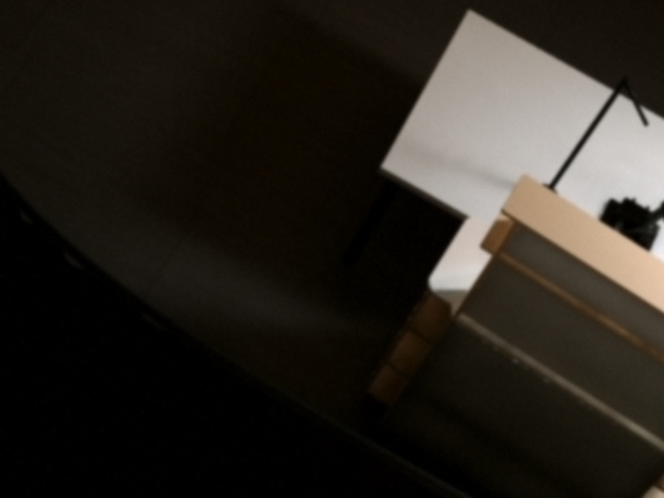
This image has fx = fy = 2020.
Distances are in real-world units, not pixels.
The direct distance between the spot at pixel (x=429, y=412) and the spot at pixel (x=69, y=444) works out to 1.0 meters.
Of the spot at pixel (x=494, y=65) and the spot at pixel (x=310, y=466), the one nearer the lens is the spot at pixel (x=310, y=466).
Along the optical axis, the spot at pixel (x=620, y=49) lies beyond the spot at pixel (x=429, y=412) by 1.2 meters.
